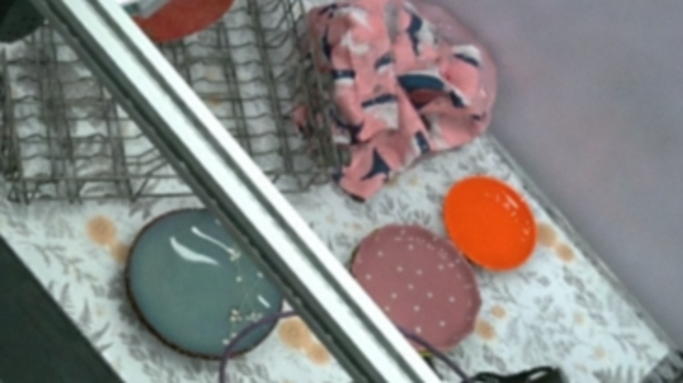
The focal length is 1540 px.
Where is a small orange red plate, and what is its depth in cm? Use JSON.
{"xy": [505, 235], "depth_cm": 226.8}
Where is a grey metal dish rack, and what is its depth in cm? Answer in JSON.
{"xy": [322, 80], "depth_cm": 216.0}
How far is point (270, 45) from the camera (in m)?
2.258
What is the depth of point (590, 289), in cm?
229.2
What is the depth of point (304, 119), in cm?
218.7
